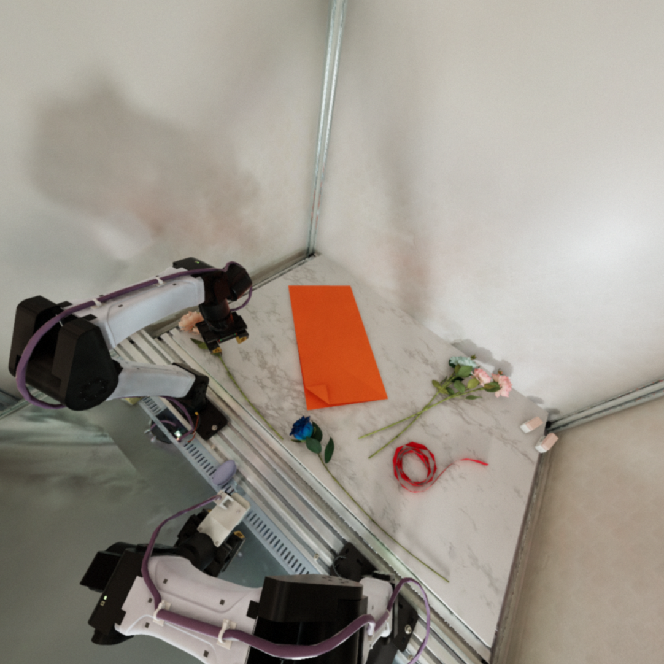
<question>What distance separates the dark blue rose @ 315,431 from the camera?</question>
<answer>Around 638 mm</answer>
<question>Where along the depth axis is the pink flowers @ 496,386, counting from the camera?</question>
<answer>Around 812 mm</answer>
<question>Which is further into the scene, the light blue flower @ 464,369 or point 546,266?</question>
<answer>The light blue flower @ 464,369</answer>
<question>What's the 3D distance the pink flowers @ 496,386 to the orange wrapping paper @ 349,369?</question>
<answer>Around 496 mm</answer>
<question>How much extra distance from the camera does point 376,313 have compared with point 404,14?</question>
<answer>Around 402 mm</answer>
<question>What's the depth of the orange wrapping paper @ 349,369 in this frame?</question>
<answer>Around 837 mm</answer>
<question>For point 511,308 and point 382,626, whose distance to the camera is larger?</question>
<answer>Point 511,308</answer>
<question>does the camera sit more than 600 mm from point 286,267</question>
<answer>Yes</answer>
